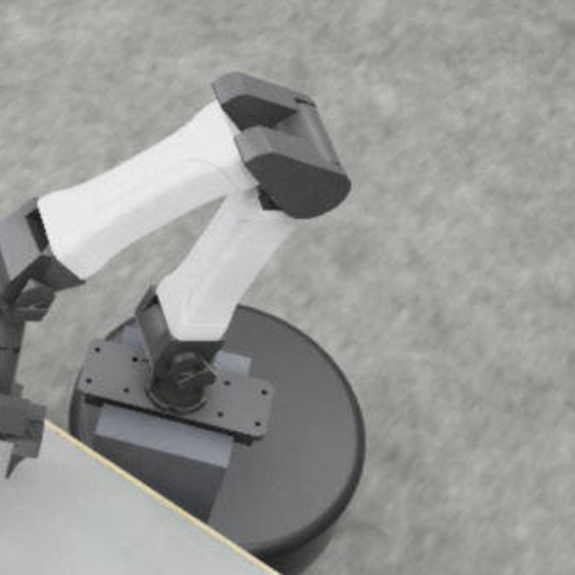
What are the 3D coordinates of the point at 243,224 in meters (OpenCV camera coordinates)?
(-0.039, -0.055, 1.355)

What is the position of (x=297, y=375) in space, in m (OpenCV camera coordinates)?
(0.015, 0.134, 2.330)

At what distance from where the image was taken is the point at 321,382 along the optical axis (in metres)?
2.331

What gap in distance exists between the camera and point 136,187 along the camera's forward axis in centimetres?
127.2

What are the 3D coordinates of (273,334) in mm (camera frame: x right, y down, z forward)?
(-21, 73, 2365)

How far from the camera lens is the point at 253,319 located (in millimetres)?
2373

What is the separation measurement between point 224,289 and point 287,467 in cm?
85.2

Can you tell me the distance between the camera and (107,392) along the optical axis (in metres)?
1.570

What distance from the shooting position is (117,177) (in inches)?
50.50

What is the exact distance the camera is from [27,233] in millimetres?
1298

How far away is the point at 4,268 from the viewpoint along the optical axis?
4.236 feet

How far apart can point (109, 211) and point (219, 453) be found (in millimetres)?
391

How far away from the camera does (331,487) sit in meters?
2.227

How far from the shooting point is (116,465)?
1.603 metres
